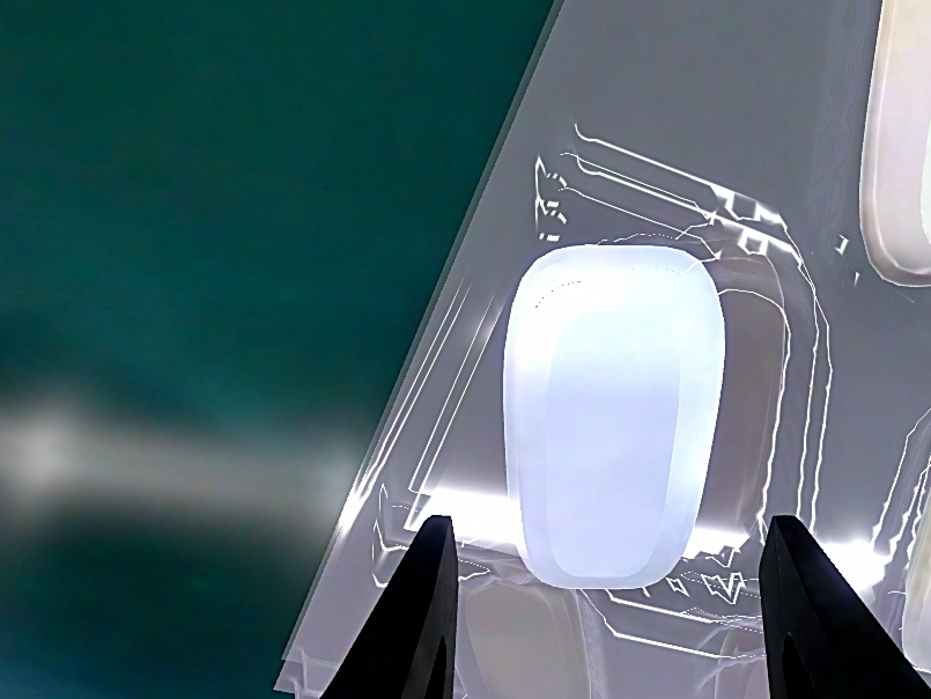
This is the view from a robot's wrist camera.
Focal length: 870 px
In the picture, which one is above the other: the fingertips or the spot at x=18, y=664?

the fingertips

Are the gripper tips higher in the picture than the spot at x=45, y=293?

no

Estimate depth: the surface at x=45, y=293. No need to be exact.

13 centimetres

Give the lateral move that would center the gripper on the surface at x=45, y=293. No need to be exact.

left: 9 centimetres

